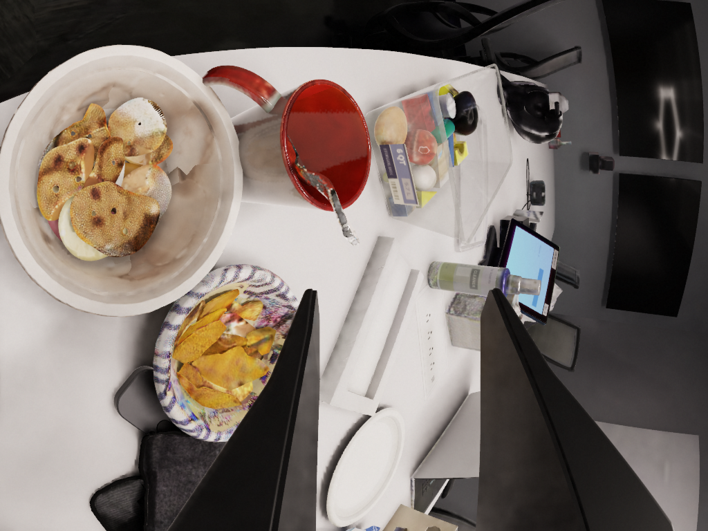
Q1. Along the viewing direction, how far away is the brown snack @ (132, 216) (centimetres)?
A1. 20.0 cm

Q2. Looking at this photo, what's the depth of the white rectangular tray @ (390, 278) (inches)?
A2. 19.1 in

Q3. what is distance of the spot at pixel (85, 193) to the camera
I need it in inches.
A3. 6.5 in

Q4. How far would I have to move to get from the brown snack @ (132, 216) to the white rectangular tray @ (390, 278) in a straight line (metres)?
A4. 0.351 m

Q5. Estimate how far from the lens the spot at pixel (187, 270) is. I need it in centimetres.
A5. 20.1 cm

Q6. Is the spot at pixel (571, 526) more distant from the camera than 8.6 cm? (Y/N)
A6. N

